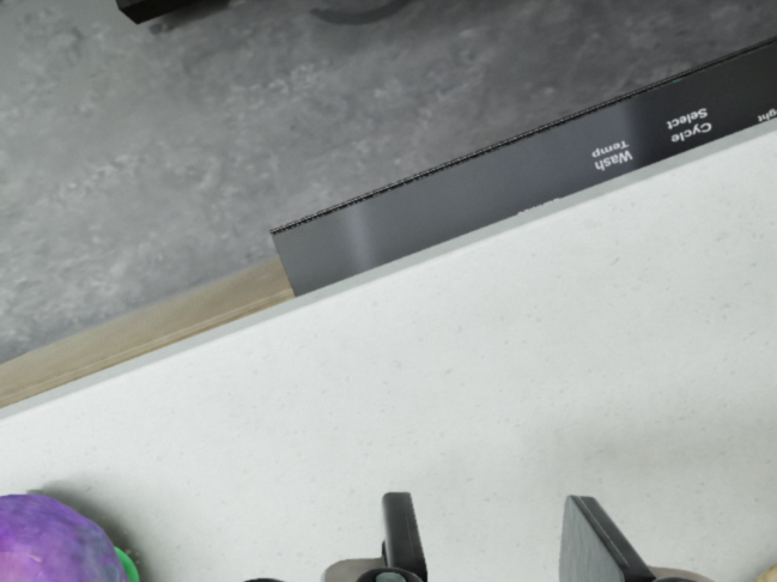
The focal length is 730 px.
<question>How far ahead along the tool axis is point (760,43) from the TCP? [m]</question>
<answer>Approximately 0.146 m.</answer>
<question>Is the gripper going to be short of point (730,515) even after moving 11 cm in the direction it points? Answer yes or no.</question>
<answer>no</answer>
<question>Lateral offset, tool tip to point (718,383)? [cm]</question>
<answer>That's 8.6 cm to the right.</answer>
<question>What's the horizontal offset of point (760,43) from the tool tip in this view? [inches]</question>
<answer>About 4.7 in to the right, I think.</answer>
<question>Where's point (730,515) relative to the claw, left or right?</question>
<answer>I'm going with right.</answer>
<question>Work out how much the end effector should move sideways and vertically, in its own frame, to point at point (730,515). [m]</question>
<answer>The gripper should go 0.095 m to the right and 0.030 m down.</answer>
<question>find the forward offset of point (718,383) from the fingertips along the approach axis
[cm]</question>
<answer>8.0 cm in the pointing direction.</answer>
